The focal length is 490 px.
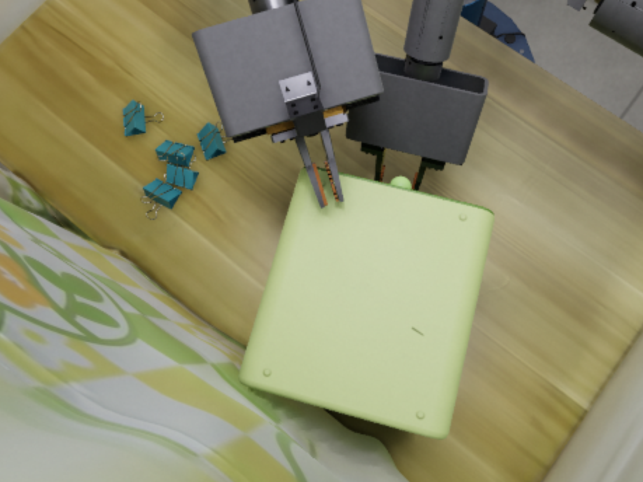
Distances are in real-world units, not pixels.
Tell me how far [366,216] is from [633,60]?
4.900ft

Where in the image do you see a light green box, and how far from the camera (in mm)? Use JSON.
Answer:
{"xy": [360, 275], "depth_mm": 439}

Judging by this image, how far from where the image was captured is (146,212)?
2.342ft

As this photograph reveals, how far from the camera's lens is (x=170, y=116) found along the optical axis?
0.75 m

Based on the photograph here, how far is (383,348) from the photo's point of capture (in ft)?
1.39

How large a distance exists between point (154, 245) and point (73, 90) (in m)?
0.28

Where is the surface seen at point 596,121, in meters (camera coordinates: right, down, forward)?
(0.395, -0.172, 0.681)

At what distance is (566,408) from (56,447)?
61.1 cm

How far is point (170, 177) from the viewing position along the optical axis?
71.3cm

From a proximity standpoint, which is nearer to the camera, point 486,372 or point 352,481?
point 352,481

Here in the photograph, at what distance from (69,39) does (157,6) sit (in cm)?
14.4

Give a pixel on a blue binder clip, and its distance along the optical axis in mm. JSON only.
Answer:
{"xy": [158, 187], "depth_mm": 707}

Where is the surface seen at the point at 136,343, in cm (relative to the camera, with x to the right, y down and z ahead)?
(-12.3, 6.9, 33.3)

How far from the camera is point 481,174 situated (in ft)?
2.23

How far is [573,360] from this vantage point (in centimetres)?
60.8

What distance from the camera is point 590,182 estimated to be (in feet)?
2.17

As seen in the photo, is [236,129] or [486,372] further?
[486,372]

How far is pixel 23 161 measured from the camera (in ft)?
2.46

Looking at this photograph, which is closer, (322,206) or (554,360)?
(322,206)
